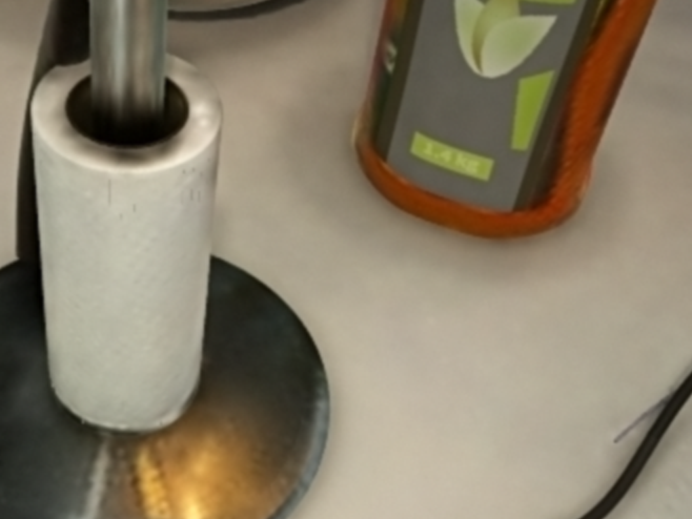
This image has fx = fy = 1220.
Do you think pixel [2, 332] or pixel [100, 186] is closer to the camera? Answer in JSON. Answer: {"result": "pixel [100, 186]"}
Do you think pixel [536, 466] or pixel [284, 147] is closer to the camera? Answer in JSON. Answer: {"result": "pixel [536, 466]"}
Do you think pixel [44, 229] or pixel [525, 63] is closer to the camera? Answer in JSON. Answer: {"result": "pixel [44, 229]"}
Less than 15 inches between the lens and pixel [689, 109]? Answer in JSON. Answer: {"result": false}
